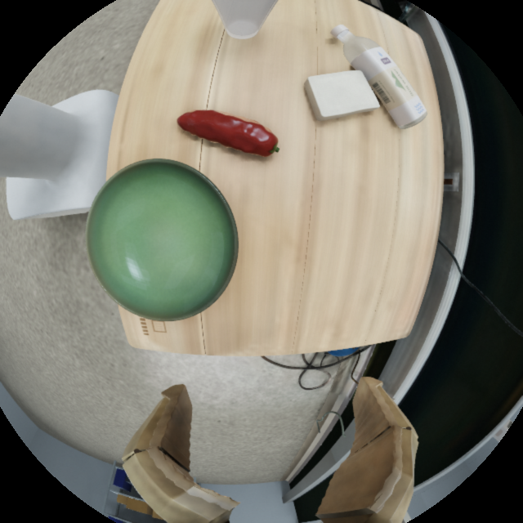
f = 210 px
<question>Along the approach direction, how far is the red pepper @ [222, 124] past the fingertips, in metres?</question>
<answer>approx. 0.141 metres</answer>
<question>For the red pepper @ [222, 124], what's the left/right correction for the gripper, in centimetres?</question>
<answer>5.4 centimetres left</answer>
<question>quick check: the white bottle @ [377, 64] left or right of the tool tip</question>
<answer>right</answer>
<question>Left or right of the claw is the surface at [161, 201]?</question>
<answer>left</answer>
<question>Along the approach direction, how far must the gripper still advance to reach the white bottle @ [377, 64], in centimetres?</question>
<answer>approx. 14.3 centimetres</answer>
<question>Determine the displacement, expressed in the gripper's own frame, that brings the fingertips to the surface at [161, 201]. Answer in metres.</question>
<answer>0.138 metres left, 0.132 metres up and 0.158 metres forward</answer>
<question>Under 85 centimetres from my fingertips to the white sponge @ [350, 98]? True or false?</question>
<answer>true</answer>
